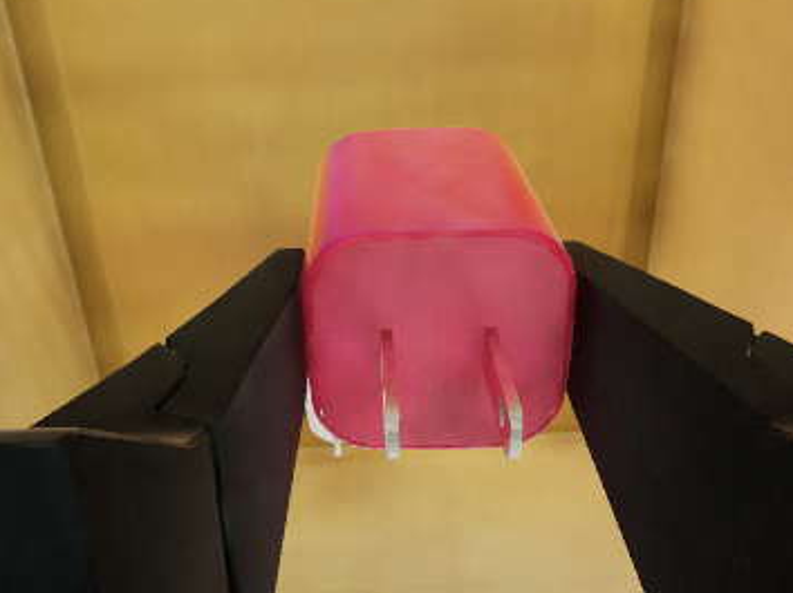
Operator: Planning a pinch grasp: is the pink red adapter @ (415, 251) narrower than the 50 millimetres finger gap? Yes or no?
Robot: Yes.
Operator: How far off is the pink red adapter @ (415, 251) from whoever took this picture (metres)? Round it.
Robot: 0.09 metres.
